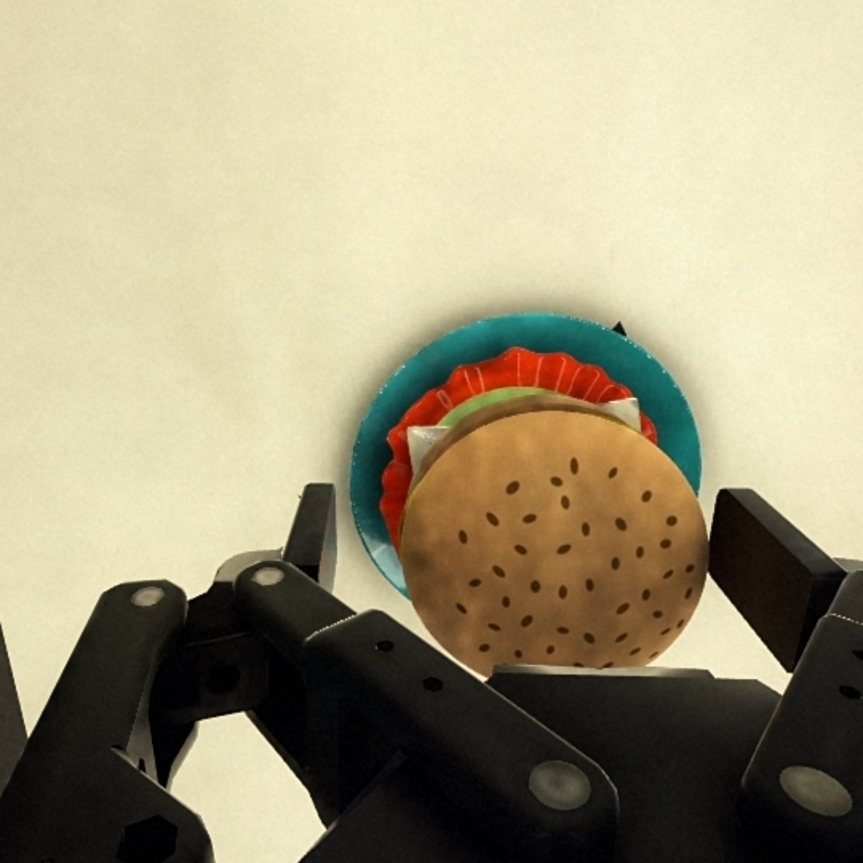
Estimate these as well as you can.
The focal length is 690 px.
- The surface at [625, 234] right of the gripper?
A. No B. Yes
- B
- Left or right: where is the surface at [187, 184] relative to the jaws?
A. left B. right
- A
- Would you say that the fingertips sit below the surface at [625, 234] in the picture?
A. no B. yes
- B
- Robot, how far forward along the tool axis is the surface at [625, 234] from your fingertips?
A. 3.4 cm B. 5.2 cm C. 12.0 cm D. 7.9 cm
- A
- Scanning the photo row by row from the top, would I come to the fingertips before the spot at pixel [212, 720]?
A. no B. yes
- B
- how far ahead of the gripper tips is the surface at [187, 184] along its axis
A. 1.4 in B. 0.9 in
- A
